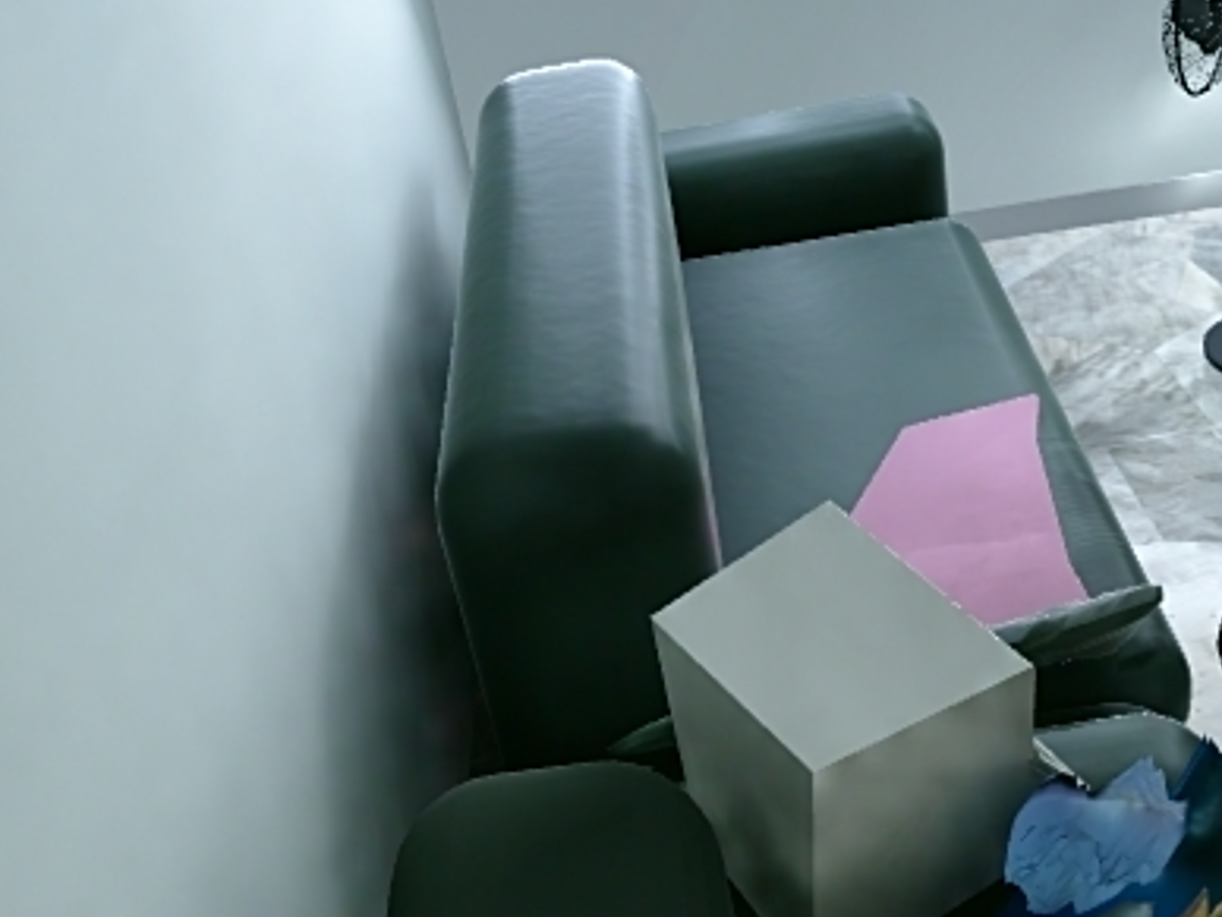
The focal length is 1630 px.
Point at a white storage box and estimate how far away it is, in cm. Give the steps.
Position in the image: (804, 694)
Edge pixels: (740, 558), (965, 900)
Size in pixels = √((965 − 740)² + (900 − 558)²) = 409 px
Real size ≈ 45.2 cm
Depth = focal length × real size / size in pixels = 1630 × 45.2 / 409 = 180.1 cm
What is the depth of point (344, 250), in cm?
268.2
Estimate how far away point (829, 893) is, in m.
1.697
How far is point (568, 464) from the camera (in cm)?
217.9
